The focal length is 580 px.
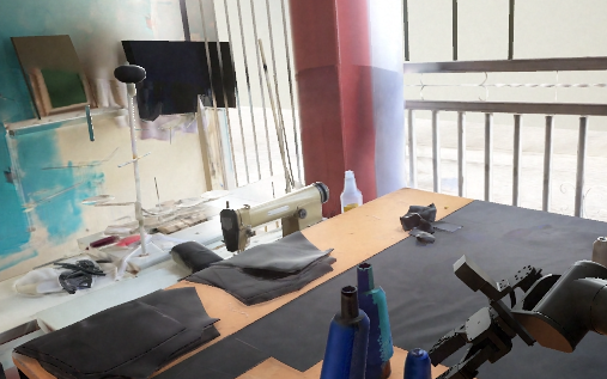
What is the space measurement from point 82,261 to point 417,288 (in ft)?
4.633

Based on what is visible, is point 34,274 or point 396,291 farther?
point 34,274

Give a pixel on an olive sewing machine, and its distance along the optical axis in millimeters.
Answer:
[237, 228], 1943 millimeters

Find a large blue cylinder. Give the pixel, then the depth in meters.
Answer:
(343, 343), 0.944 meters

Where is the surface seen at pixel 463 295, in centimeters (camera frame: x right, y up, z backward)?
(38.9, -25.8, -137.9)

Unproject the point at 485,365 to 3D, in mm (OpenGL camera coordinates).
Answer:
(354, -343, -1102)

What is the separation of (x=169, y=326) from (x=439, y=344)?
63.6 cm

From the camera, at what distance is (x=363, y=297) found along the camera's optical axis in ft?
3.413

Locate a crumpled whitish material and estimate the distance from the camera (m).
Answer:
[44, 283], 2.080 m

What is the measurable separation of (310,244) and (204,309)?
45.4 cm

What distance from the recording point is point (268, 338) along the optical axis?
1274 millimetres

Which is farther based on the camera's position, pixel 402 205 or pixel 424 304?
pixel 402 205

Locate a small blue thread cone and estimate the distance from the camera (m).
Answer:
(420, 366), 0.965 m

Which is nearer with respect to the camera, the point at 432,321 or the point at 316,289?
the point at 432,321

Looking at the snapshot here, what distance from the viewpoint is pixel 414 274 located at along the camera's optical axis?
4.983 ft

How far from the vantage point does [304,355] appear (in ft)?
3.923

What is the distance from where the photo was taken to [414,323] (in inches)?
50.31

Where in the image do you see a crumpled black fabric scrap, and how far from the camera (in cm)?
[413,214], 187.7 cm

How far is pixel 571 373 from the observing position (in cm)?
105.1

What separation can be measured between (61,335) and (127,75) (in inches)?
37.18

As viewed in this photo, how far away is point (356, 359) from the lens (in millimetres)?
950

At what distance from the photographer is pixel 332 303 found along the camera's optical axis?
140.8 centimetres
